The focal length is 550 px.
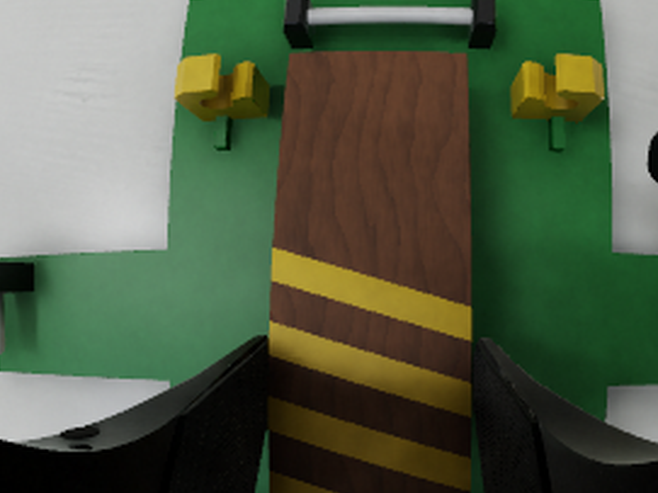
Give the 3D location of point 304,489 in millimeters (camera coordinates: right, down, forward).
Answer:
(-8, 63, 135)

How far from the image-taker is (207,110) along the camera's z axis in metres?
0.18

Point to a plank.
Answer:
(360,251)

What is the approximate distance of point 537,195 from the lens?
0.589 feet

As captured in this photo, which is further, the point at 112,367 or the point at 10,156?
the point at 10,156

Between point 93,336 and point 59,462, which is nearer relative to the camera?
point 59,462

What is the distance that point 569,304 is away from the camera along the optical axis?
0.17 meters

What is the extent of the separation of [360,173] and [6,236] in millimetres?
168

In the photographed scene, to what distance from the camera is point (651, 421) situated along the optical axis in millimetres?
175

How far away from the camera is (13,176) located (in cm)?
22.1

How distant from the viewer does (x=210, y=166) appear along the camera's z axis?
0.20 m

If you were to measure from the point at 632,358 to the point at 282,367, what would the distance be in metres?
0.12

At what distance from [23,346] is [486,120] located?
0.20 metres

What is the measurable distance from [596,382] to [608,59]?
0.409ft

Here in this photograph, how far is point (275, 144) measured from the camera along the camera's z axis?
194 mm

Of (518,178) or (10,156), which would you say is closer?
(518,178)

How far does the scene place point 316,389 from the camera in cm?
14.0

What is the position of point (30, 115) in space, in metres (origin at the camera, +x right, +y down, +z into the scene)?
(-0.136, -0.062, 0.222)
